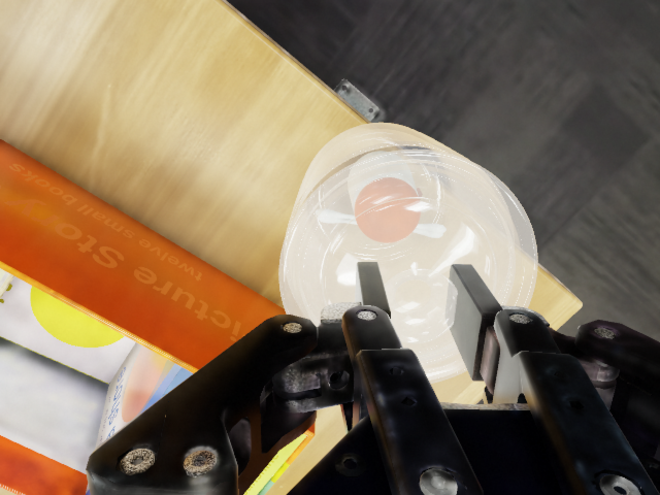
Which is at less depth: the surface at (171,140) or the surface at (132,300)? the surface at (132,300)
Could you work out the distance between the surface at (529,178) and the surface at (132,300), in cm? 96.9 cm
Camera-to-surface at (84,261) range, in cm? 22.3 cm
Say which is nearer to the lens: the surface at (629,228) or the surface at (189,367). the surface at (189,367)
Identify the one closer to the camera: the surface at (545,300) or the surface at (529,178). the surface at (545,300)
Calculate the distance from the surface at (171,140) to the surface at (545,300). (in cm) 23.8 cm
